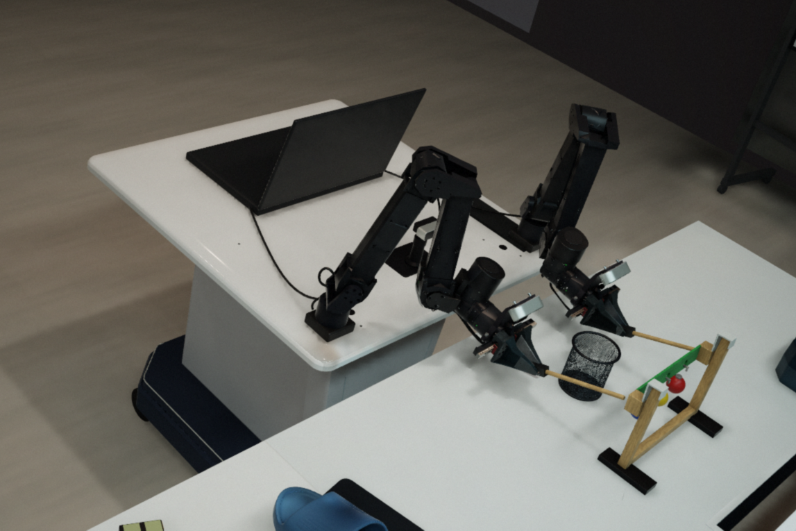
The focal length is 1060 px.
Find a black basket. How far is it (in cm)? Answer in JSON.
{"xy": [589, 379], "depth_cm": 200.2}
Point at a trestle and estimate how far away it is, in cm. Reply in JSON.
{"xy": [630, 471], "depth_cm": 179.6}
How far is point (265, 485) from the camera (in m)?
1.625
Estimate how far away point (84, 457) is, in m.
2.581
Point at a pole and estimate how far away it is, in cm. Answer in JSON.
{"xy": [544, 370], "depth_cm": 186.0}
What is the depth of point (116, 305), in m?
3.080
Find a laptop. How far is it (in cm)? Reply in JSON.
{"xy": [352, 155], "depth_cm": 230.7}
